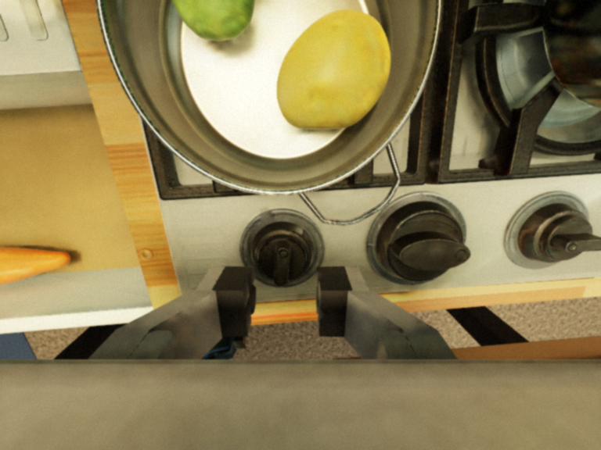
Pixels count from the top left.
**Determine the axial distance between the fingertips and point x=196, y=56. No need to be exact. Answer in a sentence.**
In the pointing direction, the distance still to close between the jaws and point x=196, y=56 is 3 cm.

**Left/right offset of the knob seen at x=271, y=258 with respect to the end effector? No need to be exact. Answer in a sentence.**
The left-right offset of the knob seen at x=271, y=258 with respect to the end effector is 1 cm to the left.

**What is the distance that the fingertips are from the yellow potato seen at x=327, y=79? No need to be exact. Answer in a sentence.**
Distance from the claw tips to the yellow potato seen at x=327, y=79 is estimated at 7 cm.

**what's the side-to-side gap from the fingers to point x=196, y=56
No need to be exact. Answer in a sentence.**
The left/right displacement of point x=196, y=56 relative to the tool tip is 4 cm to the left.

**How far does the hand need to go straight ahead to be even with the knob seen at x=271, y=258? No need to be exact. Answer in a sentence.**
Along where the gripper points, the separation between its tips and the knob seen at x=271, y=258 is 4 cm.

**Please find the distance between point x=357, y=258 and the gripper's fingertips. No need to be exact. Answer in a sentence.**
Point x=357, y=258 lies roughly 7 cm from the fingertips.

**What's the z-distance of point x=259, y=316 from the camera? No need to be exact. Answer in a sentence.**
The depth of point x=259, y=316 is 17 cm.

